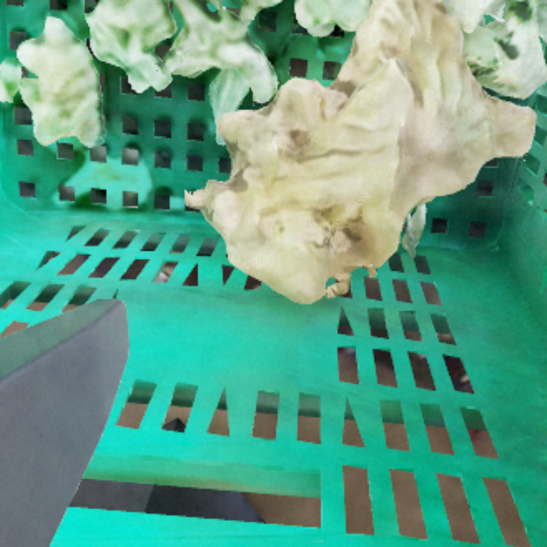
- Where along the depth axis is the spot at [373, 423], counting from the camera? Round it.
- 25 centimeters.
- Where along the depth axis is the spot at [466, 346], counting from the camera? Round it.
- 31 centimeters.
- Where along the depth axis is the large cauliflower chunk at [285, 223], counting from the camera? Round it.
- 32 centimeters.
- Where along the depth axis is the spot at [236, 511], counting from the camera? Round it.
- 53 centimeters.
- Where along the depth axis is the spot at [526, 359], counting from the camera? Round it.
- 30 centimeters.
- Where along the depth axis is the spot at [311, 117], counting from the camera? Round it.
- 33 centimeters.
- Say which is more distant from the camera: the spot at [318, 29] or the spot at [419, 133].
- The spot at [318, 29].
